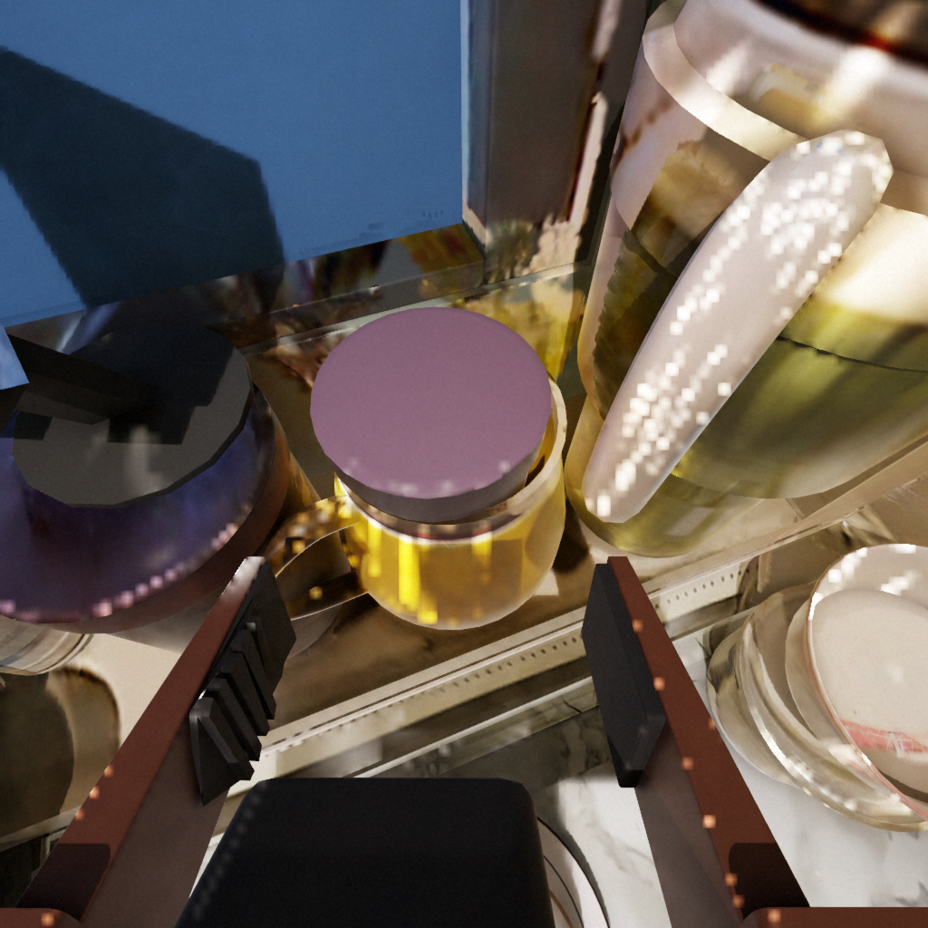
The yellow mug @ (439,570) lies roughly 1.2 in from the fingertips.
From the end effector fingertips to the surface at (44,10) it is 6.3 in.
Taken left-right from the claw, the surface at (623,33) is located 1.9 in right.
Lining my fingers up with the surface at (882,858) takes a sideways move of 9.1 in right.
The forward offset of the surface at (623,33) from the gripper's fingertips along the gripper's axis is 3.6 in.
